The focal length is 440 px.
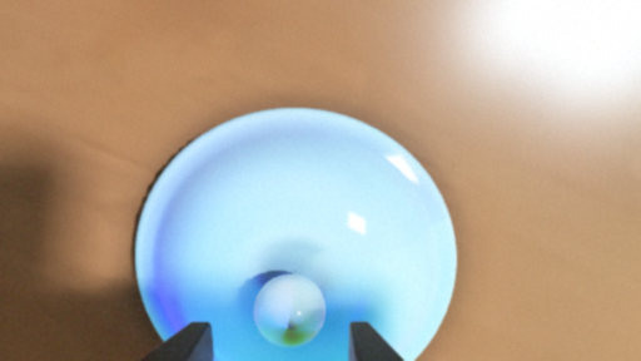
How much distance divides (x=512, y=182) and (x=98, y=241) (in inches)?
5.40

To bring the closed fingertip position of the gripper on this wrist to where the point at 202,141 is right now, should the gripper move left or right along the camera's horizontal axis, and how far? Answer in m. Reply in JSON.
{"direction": "left", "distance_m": 0.026}

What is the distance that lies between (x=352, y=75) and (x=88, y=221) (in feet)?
0.320

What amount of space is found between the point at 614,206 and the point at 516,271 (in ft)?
0.123

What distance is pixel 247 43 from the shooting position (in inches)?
5.23

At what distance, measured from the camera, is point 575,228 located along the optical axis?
0.146 metres

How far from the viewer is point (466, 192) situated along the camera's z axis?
0.469 ft

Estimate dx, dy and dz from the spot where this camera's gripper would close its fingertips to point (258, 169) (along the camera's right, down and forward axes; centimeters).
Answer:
(-0.9, -4.0, 2.4)

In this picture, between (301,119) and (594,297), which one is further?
(594,297)

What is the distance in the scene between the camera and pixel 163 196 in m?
0.133

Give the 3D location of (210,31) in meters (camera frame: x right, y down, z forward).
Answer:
(-0.033, -0.045, 0.132)

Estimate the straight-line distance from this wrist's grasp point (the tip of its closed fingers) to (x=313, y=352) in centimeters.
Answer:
3.2

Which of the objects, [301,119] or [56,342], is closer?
[301,119]

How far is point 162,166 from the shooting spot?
0.461ft

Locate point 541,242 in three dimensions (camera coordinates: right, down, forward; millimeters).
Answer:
(74, 21, 147)

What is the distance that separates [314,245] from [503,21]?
8.7 cm

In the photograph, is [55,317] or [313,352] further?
[55,317]

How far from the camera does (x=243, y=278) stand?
0.402 ft

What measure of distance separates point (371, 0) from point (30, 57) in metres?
0.104

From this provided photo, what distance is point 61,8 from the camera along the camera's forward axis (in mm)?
131

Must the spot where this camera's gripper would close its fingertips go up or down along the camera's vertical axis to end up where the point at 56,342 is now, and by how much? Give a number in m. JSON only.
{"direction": "down", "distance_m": 0.020}

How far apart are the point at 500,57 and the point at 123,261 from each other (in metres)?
0.138

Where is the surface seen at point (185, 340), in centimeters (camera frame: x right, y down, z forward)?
(-2.7, 3.2, 8.7)

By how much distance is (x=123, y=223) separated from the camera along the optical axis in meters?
0.144

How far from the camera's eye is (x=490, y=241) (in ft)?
0.480
